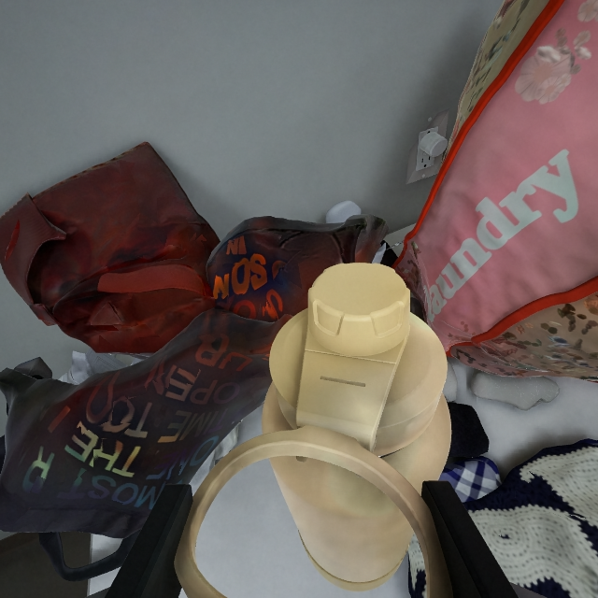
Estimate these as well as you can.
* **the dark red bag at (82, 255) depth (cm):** 36.9
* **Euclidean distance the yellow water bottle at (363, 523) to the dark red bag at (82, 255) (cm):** 40.5
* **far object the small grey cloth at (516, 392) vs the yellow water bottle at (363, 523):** small grey cloth
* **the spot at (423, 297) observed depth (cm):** 44.3
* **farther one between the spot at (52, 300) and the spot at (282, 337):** spot at (52, 300)
